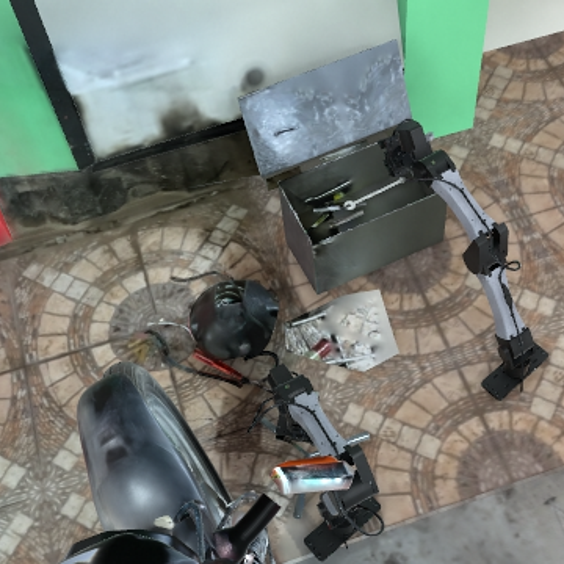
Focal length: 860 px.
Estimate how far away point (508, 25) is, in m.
2.972
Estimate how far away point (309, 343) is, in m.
2.387
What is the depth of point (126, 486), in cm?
135.2
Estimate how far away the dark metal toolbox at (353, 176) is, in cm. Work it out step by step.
Physical size ≈ 59.6 cm
Edges: (314, 69), (386, 264)
Apparent size = sqrt((386 - 314)^2 + (264 - 69)^2) = 208 px
Distance from the camera = focal length * physical size / apparent size = 860 * 59.6 / 208 = 246.4 cm
